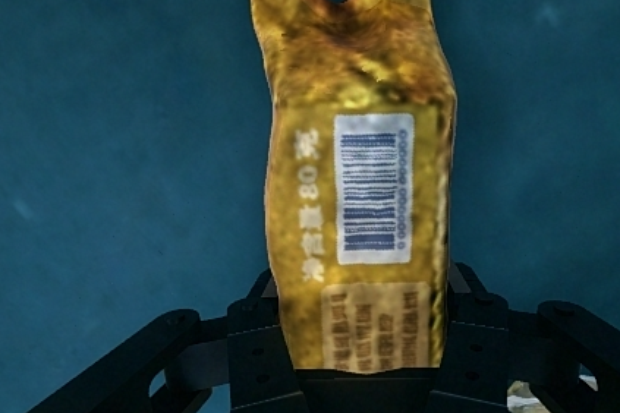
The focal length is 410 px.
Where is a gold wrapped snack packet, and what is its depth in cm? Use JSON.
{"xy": [387, 224], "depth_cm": 10.6}
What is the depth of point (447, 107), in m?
0.100
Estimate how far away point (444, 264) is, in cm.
11.2
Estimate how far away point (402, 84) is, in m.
0.100
